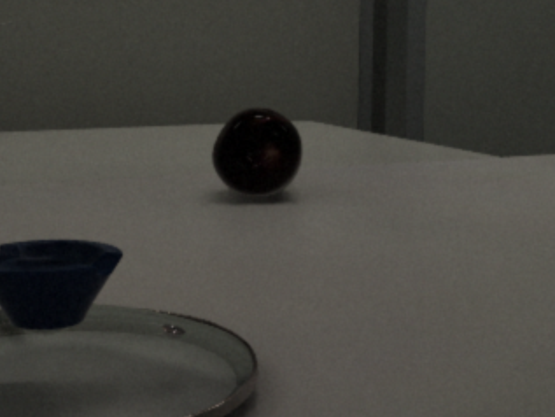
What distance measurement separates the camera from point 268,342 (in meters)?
0.479

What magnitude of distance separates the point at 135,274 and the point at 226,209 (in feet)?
0.757

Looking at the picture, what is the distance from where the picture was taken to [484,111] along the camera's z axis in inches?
69.92

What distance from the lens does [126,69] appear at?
165.9 centimetres

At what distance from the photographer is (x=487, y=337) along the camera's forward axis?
48.6cm

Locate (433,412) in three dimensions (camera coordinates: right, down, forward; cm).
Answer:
(6.0, 7.8, 39.1)

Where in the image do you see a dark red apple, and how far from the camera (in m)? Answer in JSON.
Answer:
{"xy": [263, 160], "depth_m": 0.862}

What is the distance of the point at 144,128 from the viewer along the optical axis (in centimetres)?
159.0

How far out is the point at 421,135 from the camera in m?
1.833

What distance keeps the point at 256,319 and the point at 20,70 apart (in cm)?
117.2

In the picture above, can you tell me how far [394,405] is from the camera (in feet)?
1.305

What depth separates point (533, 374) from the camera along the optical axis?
0.434 meters

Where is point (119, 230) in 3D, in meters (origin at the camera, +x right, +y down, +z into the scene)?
(-0.116, 0.016, 0.749)
